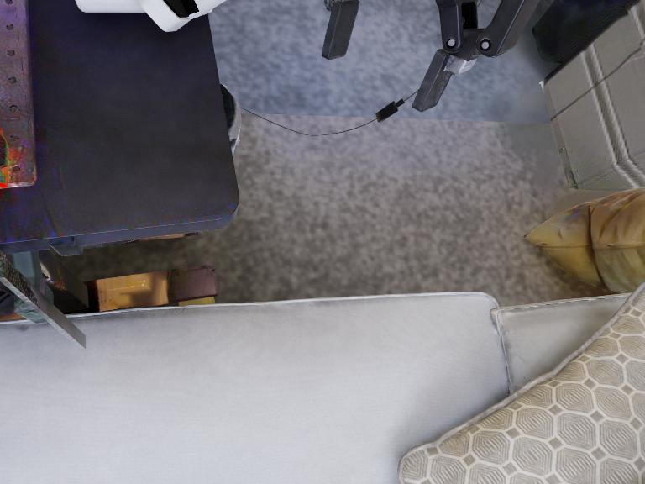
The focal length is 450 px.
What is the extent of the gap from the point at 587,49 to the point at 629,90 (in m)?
0.210

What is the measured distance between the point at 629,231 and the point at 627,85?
16.90 inches

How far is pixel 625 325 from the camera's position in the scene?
27.17 inches

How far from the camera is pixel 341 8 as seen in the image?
11.57 inches

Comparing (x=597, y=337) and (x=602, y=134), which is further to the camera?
(x=602, y=134)

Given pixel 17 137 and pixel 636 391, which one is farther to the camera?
pixel 636 391

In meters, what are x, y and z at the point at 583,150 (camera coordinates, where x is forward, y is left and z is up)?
(1.403, -0.776, 0.273)

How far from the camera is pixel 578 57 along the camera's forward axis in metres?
1.419

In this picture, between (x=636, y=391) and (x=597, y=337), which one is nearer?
(x=636, y=391)

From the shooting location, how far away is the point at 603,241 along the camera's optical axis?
1.175 meters

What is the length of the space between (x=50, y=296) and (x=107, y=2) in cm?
26.6

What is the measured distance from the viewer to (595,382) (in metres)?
0.625

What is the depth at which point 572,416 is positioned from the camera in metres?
0.596

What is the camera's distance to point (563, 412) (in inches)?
23.69

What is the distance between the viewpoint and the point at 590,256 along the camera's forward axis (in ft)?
3.981

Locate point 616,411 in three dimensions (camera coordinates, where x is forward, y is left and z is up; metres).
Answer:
(0.595, -0.370, -0.214)

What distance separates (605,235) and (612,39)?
575 millimetres
